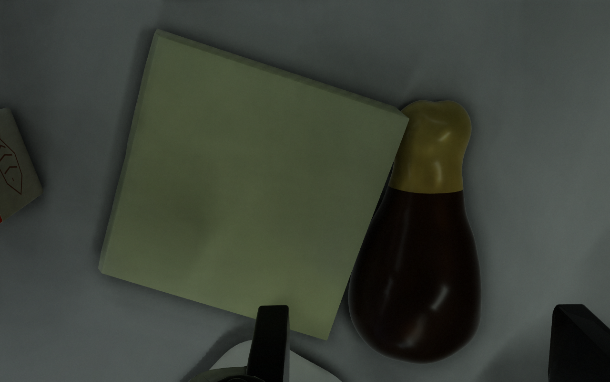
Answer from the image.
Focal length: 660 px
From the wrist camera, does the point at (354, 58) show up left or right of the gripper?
left
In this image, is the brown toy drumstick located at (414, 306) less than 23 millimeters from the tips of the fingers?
no
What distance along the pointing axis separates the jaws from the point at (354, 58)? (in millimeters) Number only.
58
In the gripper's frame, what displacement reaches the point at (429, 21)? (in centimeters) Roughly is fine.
1 to the right, 8 up, 6 forward
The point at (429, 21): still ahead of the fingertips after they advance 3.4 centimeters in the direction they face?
yes
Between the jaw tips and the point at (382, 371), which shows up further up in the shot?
the jaw tips
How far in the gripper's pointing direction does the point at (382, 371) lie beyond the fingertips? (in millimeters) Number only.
59
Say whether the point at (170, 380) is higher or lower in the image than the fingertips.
lower
